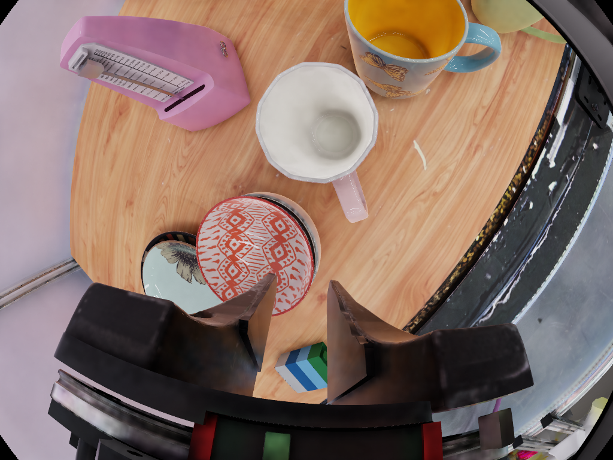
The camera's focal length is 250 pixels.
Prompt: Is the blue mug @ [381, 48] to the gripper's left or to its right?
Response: Right.

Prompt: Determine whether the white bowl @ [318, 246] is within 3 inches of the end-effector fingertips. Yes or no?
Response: No.

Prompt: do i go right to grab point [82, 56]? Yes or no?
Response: No.

